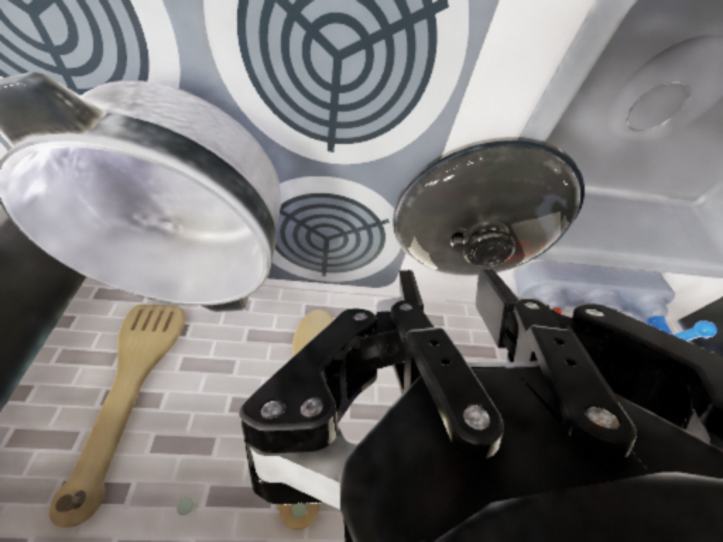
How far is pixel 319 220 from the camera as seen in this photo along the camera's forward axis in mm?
241

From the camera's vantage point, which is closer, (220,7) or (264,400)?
(264,400)

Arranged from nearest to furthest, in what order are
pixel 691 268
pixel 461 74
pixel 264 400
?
1. pixel 264 400
2. pixel 461 74
3. pixel 691 268

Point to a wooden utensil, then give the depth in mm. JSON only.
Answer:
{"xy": [136, 343], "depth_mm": 259}

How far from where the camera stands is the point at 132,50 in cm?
15.4

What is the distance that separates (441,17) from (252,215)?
0.120 meters

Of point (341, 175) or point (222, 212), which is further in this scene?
point (222, 212)

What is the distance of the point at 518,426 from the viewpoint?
2.85 inches

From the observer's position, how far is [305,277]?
29.9 centimetres

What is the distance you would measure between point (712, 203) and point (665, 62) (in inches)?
6.15

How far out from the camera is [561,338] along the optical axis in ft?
0.311

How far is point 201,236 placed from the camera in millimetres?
248

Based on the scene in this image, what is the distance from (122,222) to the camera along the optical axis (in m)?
0.220

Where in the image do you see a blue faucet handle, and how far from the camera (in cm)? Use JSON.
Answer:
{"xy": [689, 335], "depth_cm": 24.6}

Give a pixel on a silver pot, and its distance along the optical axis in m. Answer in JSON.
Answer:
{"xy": [191, 237], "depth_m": 0.247}

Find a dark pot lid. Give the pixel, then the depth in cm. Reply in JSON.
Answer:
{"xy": [511, 195], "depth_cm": 19.0}

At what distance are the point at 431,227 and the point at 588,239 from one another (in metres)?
0.145

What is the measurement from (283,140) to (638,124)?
0.264 meters

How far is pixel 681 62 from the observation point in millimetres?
213

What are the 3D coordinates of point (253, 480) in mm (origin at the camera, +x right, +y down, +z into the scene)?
(-27, 53, 84)

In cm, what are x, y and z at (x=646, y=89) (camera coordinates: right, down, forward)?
(19.6, -12.5, 22.7)
